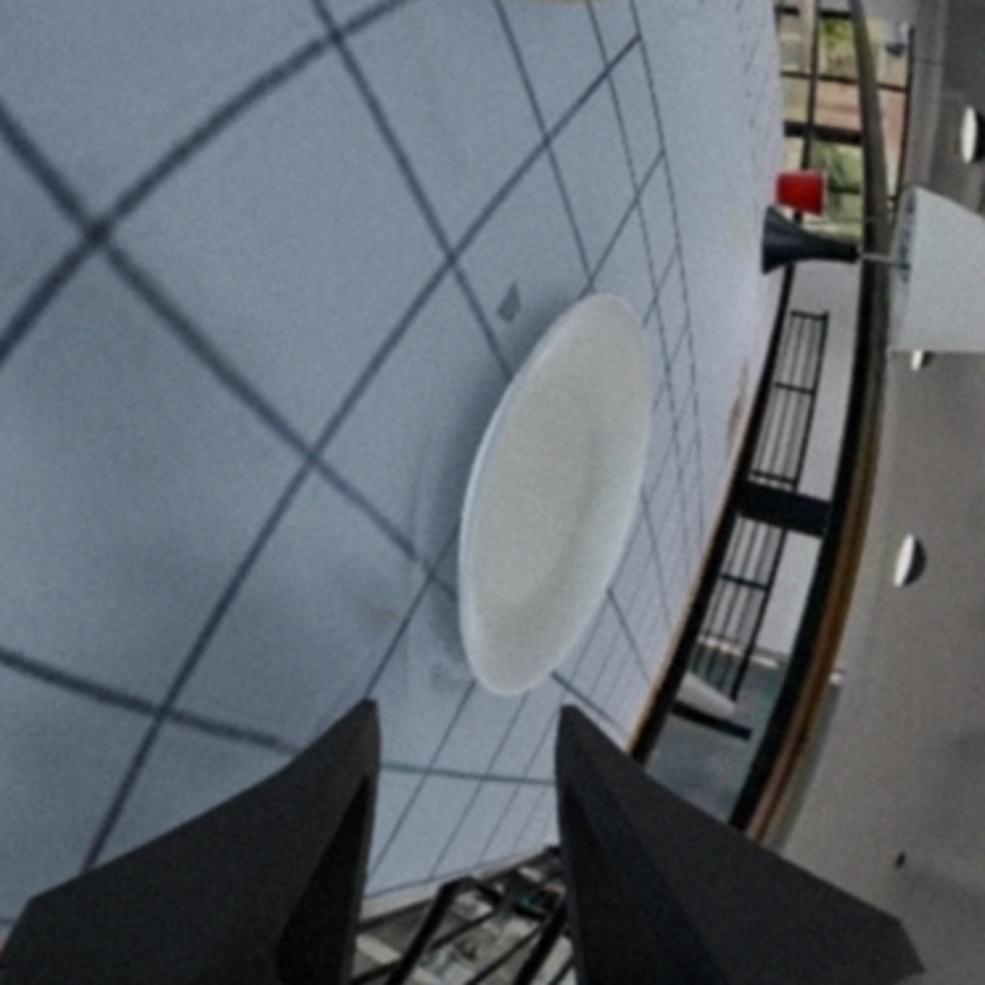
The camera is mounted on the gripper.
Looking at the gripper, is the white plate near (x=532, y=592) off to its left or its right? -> right
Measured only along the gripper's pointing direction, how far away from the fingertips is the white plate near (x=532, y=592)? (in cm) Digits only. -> 13.2
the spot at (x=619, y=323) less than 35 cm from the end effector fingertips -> yes
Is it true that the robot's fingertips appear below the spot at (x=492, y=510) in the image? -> yes
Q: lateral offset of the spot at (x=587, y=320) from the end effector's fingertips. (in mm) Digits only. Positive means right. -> 40
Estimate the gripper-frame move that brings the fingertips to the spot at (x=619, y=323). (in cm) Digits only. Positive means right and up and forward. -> 5.6, 6.5, 14.1
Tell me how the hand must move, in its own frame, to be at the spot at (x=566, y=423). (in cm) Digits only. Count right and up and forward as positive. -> 3.7, 2.4, 14.4
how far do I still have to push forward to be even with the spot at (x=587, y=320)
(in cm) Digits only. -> 11.9
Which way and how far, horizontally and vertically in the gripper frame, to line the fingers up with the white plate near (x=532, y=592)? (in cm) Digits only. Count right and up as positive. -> 2.4, -4.7
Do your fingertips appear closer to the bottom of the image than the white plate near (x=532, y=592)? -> yes
